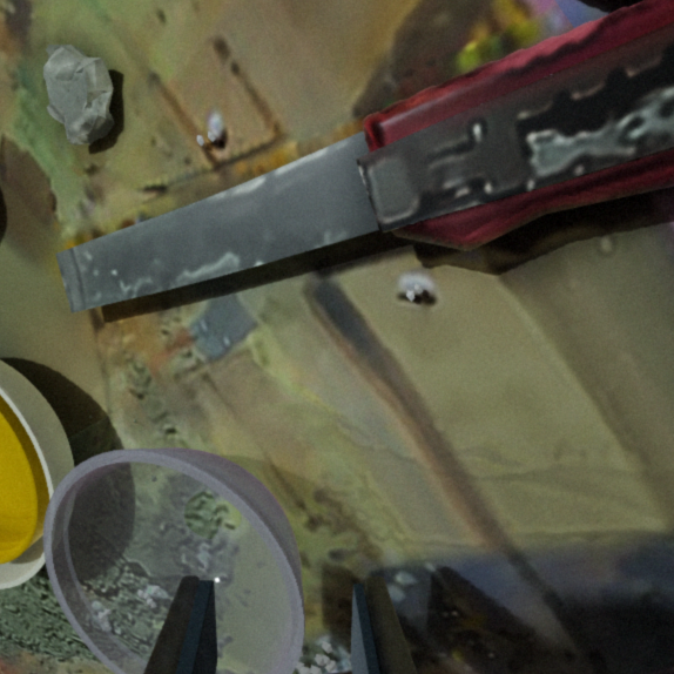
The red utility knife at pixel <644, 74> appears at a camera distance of 0.095m.
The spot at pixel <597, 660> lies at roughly 0.137m from the camera.
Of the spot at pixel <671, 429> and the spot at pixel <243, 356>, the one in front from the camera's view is the spot at pixel <671, 429>.
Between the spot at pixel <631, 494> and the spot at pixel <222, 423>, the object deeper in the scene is the spot at pixel <222, 423>.
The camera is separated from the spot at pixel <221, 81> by 0.132m.
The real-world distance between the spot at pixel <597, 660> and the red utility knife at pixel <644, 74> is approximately 0.133m.
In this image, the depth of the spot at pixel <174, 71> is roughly 0.135m.
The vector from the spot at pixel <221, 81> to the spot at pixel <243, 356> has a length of 0.068m.
